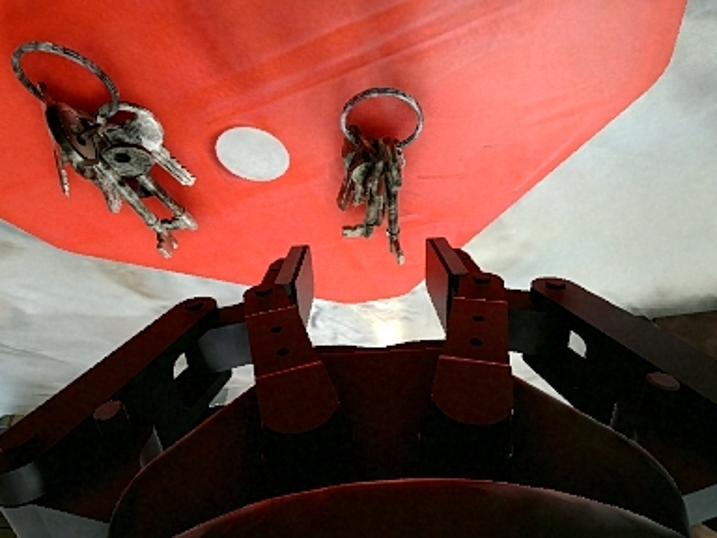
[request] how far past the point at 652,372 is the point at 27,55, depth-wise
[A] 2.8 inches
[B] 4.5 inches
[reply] [A] 2.8 inches
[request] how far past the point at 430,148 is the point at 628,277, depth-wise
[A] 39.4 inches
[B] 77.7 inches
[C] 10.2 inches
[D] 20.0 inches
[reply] [A] 39.4 inches
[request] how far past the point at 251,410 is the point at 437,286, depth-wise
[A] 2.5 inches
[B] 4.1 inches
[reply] [A] 2.5 inches
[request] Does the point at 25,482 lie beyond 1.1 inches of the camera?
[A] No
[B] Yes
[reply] [B] Yes
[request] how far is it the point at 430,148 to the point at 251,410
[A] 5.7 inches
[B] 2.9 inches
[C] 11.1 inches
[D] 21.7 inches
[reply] [A] 5.7 inches
